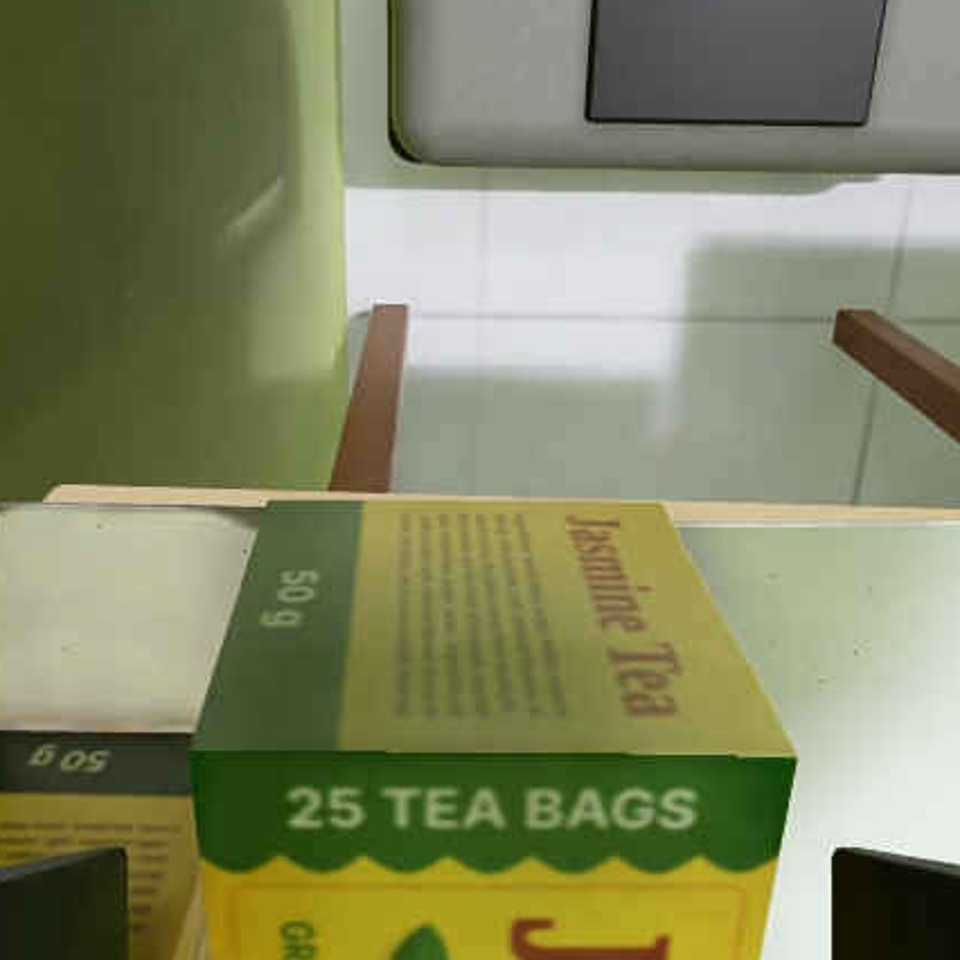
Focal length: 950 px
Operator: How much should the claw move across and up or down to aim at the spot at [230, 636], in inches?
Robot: Left: 1.1 inches / up: 1.1 inches
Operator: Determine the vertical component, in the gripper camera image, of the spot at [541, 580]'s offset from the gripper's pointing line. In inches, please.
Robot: Up: 1.2 inches
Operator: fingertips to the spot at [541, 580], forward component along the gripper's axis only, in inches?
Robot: 0.8 inches
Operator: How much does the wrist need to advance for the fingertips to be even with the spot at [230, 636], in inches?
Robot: 0.3 inches
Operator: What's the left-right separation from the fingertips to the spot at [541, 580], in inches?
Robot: Right: 0.4 inches
